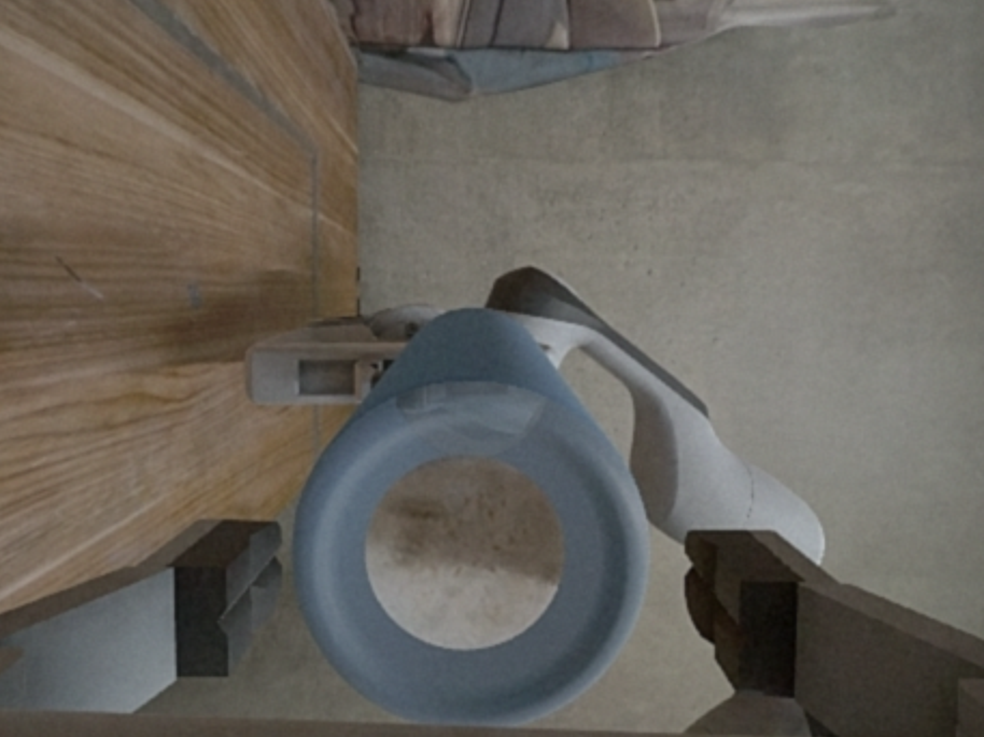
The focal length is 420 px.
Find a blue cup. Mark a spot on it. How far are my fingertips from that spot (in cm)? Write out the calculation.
Where the fingertips would meet: at (480, 555), depth ≈ 8.3 cm
Blue cup: at (481, 520), depth ≈ 8.1 cm
Ahead = object depth − fingertip depth = 8.1 − 8.3 = -0.2 cm
Right of the fingertips ≈ 0.0 cm
Down from the fingertips ≈ -0.8 cm
Total distance = √(ahead² + right² + down²) = √((-0.2)² + 0.0² + (-0.8)²) = 0.8 cm
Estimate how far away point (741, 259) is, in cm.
86.1
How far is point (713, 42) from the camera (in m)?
0.857
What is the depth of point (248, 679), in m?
0.866
